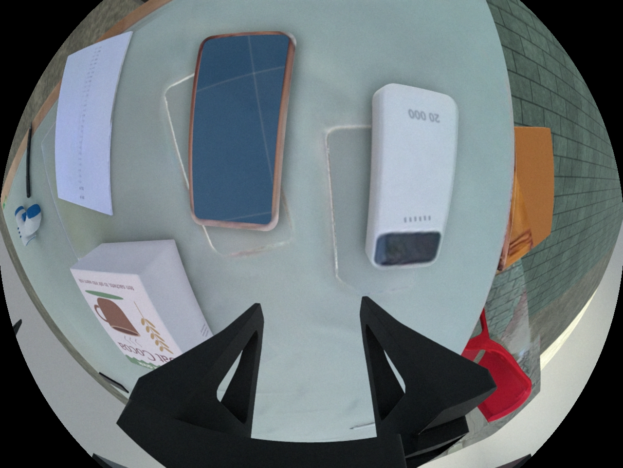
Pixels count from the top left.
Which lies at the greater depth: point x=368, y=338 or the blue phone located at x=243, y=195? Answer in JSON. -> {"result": "blue phone located at x=243, y=195"}
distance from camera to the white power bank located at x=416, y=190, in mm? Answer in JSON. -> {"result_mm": 151}
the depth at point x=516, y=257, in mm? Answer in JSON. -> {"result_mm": 425}
